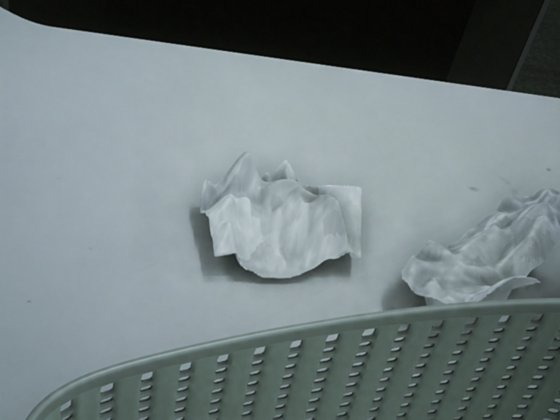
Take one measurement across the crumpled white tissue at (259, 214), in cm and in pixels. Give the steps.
Actual size ≈ 6.8 cm
Opposite edges: (200, 202), (360, 237)
Size in the image = √((360 - 200)² + (237 - 202)²) = 164 px
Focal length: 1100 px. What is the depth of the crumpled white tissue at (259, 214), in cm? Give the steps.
Distance = focal length × actual size / size in the image = 1100 × 6.8 / 164 = 45.6 cm
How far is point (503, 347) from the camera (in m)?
0.346
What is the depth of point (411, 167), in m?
0.507
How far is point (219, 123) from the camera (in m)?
0.504
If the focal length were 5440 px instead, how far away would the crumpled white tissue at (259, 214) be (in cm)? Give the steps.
Distance = focal length × actual size / size in the image = 5440 × 6.8 / 164 = 225.6 cm
